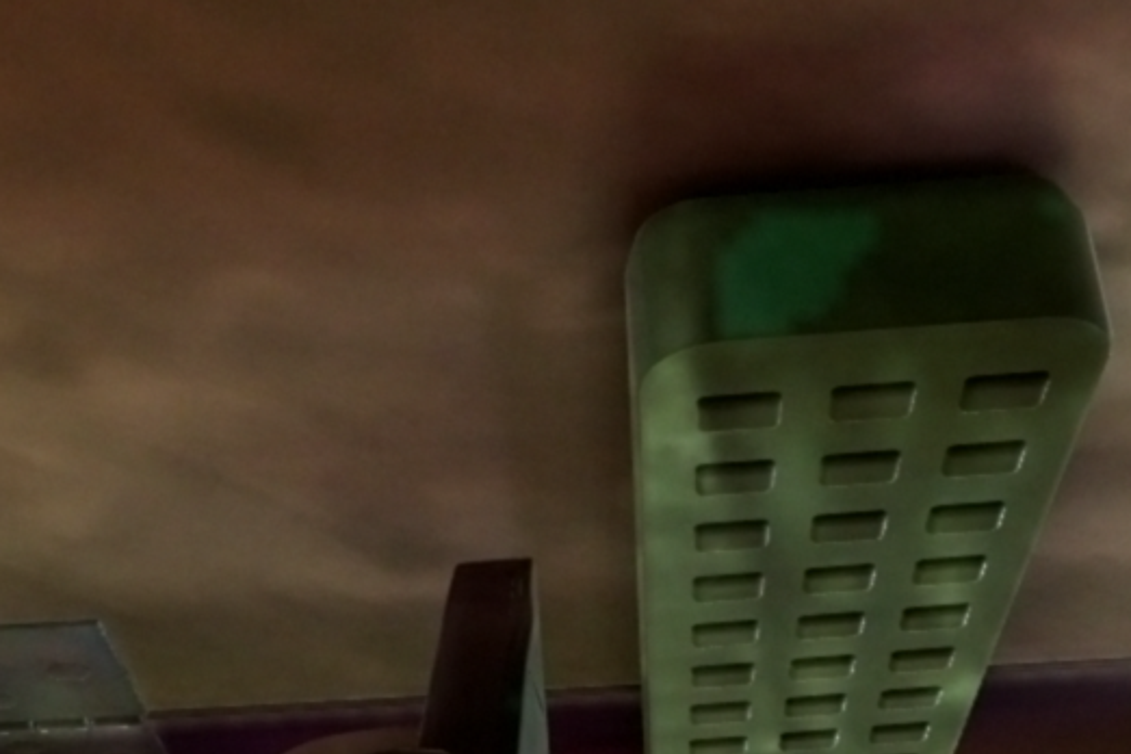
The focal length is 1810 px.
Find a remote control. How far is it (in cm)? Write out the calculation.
Location: (865, 603)
Edges: (635, 531), (1046, 515)
Size in pixels = √((1046 − 635)² + (531 − 515)²) = 411 px
Physical size ≈ 4.6 cm
Depth = focal length × physical size ÷ size in pixels = 1810 × 4.6 ÷ 411 = 20.3 cm
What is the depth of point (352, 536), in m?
0.236
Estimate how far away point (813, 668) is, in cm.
23.4
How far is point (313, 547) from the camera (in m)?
0.238
